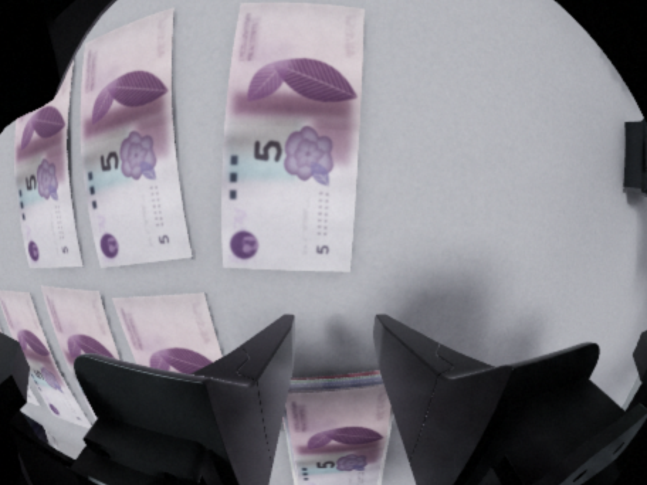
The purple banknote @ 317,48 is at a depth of 11.5 cm.
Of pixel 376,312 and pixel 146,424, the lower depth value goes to pixel 146,424.
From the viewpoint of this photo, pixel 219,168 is 12.6 cm away.
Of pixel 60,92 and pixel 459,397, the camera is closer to pixel 459,397.
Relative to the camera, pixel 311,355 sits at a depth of 15.3 cm.
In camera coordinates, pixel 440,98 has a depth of 12.6 cm.
